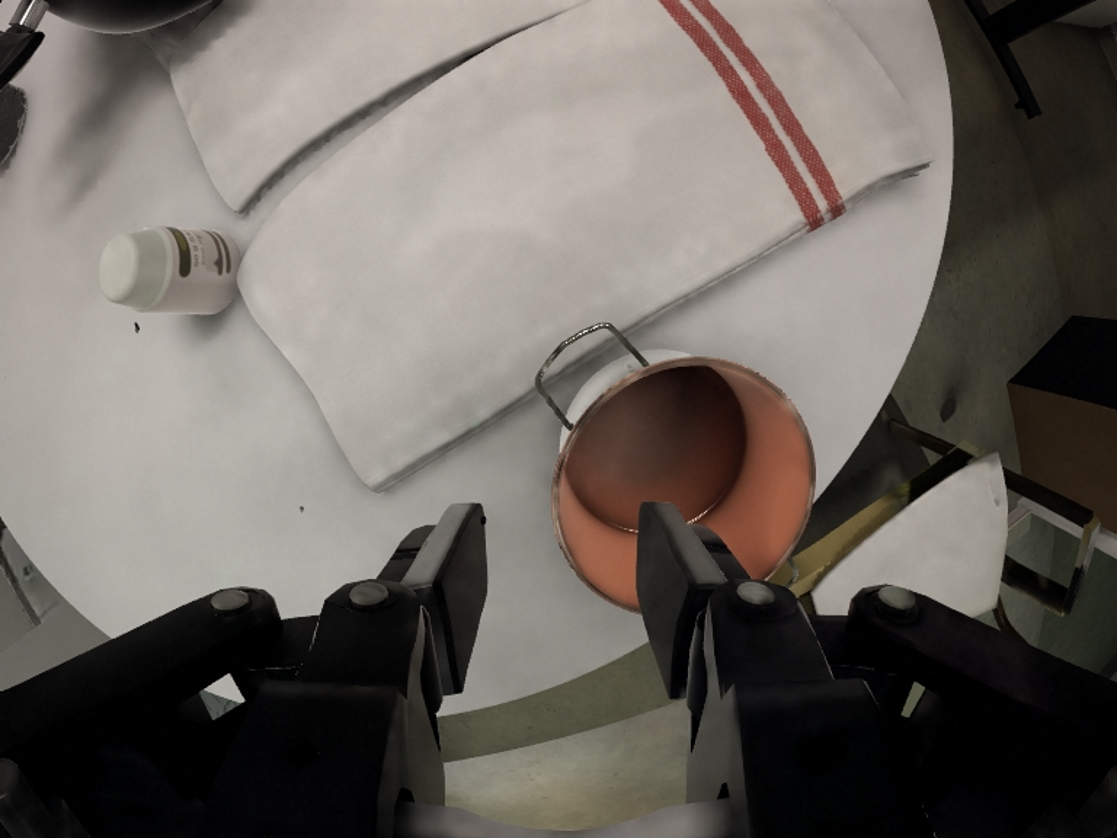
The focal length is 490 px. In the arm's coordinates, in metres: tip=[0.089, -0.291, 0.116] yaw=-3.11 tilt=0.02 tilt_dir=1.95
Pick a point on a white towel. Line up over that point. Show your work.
White towel: pixel (650, 181)
Where the gripper would land: (559, 470)
Error right in the picture ≈ 0.039 m
Error up in the picture ≈ 0.108 m
Picture right, in the arm's axes = (cos(yaw), sin(yaw)) = (cos(-3.11), sin(-3.11)) = (-1.000, -0.032)
Picture up, in the arm's axes = (-sin(yaw), cos(yaw)) = (0.032, -1.000)
Move = error right × picture right + error up × picture up = 0.039 × (-1.000, -0.032) + 0.108 × (0.032, -1.000) = (-0.036, -0.109) m
Goal = tip + move = (0.089, -0.291) + (-0.036, -0.109) = (0.053, -0.400) m
Length of the move = √((-0.036)² + (-0.109)²) = 0.115 m
Lined up to begin with (within 0.02 m)? 0.115 ≥ 0.02, so no
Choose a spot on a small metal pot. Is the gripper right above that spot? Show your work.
Small metal pot: pixel (684, 440)
Where the gripper would land: (559, 470)
Error right in the picture ≈ 0.058 m
Error up in the picture ≈ -0.007 m (measured parallel to the ground, though from here the point appears above the landing spot)
Picture right, in the arm's axes = (cos(yaw), sin(yaw)) = (cos(-3.11), sin(-3.11)) = (-1.000, -0.032)
Picture up, in the arm's axes = (-sin(yaw), cos(yaw)) = (0.032, -1.000)
Move = error right × picture right + error up × picture up = 0.058 × (-1.000, -0.032) + (-0.007) × (0.032, -1.000) = (-0.058, 0.005) m
Goal = tip + move = (0.089, -0.291) + (-0.058, 0.005) = (0.031, -0.286) m
Length of the move = √((-0.058)² + 0.005²) = 0.058 m
Lined up (within 0.02 m)? 0.058 ≥ 0.02, so no
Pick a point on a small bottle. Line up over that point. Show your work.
Small bottle: pixel (214, 258)
Where the gripper would land: (559, 470)
Error right in the picture ≈ -0.158 m
Error up in the picture ≈ 0.084 m
Picture right, in the arm's axes = (cos(yaw), sin(yaw)) = (cos(-3.11), sin(-3.11)) = (-1.000, -0.032)
Picture up, in the arm's axes = (-sin(yaw), cos(yaw)) = (0.032, -1.000)
Move = error right × picture right + error up × picture up = -0.158 × (-1.000, -0.032) + 0.084 × (0.032, -1.000) = (0.161, -0.079) m
Goal = tip + move = (0.089, -0.291) + (0.161, -0.079) = (0.250, -0.370) m
Length of the move = √(0.161² + (-0.079)²) = 0.179 m
Lined up to begin with (within 0.02 m)? 0.179 ≥ 0.02, so no
